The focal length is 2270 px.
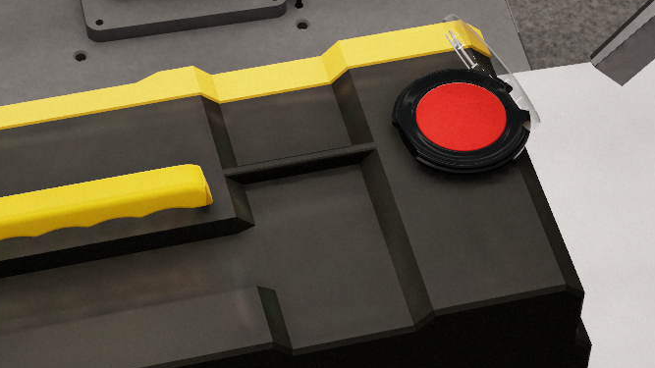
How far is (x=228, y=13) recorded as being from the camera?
189.8 centimetres

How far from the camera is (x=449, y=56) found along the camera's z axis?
39.93 inches

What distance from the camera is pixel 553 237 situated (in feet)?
3.13

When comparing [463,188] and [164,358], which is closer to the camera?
[164,358]

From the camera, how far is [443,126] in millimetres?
977

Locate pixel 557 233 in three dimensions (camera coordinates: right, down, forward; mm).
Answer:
(97, 21, 960)

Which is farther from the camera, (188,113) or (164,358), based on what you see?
(188,113)

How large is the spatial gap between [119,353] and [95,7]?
1.02 meters

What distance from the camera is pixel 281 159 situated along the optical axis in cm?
97.4

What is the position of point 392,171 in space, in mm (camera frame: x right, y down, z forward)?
(28, -5, 971)

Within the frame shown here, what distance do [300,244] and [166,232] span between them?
0.184 ft

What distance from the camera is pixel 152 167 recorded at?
3.181 ft

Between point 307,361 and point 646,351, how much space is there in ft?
1.36

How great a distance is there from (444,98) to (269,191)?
0.09 meters

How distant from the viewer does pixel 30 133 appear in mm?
980

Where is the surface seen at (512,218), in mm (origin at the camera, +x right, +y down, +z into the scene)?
(78, 14, 956)

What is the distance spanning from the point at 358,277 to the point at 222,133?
0.313 feet

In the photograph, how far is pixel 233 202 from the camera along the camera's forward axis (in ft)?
3.15

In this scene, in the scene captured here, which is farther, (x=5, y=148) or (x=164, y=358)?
(x=5, y=148)

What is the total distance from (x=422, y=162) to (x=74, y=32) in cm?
97.3

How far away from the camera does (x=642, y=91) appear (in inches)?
56.00
